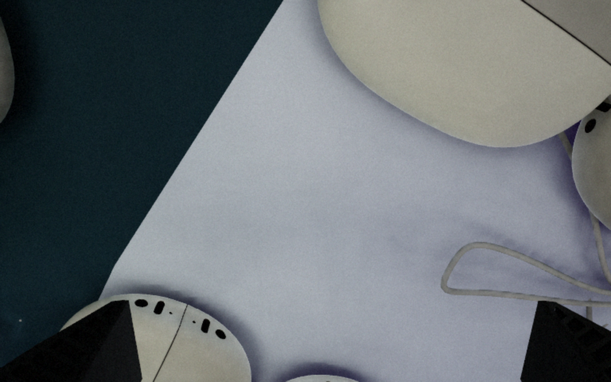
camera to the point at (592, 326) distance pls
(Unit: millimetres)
114 mm
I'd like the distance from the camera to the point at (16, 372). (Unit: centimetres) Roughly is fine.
10 cm
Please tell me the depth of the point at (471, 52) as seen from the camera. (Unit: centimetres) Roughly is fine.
14 cm
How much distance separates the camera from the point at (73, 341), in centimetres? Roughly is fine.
11 cm
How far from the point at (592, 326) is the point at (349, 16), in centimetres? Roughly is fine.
11 cm
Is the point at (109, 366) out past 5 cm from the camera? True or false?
True
